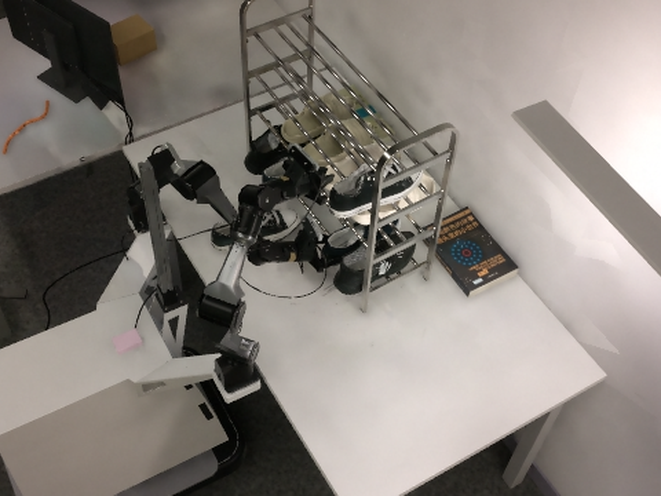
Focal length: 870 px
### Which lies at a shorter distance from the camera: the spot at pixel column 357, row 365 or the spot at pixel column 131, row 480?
the spot at pixel column 357, row 365

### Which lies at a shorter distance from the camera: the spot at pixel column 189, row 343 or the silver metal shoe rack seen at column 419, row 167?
the silver metal shoe rack seen at column 419, row 167

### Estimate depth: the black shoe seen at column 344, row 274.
7.6 feet

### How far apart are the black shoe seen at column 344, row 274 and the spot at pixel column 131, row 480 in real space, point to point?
3.2 feet

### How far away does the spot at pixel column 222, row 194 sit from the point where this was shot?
7.4 feet

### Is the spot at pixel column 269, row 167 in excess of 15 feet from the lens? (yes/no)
no

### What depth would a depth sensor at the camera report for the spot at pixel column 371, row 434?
7.2 feet

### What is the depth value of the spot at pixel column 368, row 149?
7.9 feet

